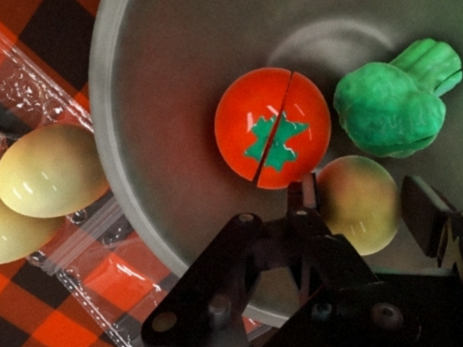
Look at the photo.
How big is the green broccoli toy at pixel [399, 104] along its longest side? Give it in mm. Format: JSON
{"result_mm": 55}
open gripper how much for the green broccoli toy at pixel [399, 104]? Give it in mm. Format: JSON
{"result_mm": 36}
At what distance from the camera does the egg at pixel [32, 187] appear? Give it in mm. Format: JSON
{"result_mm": 146}
Could you estimate how far the red tomato toy at pixel [302, 151] is from the camera? Give it in mm. Format: JSON
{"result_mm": 159}
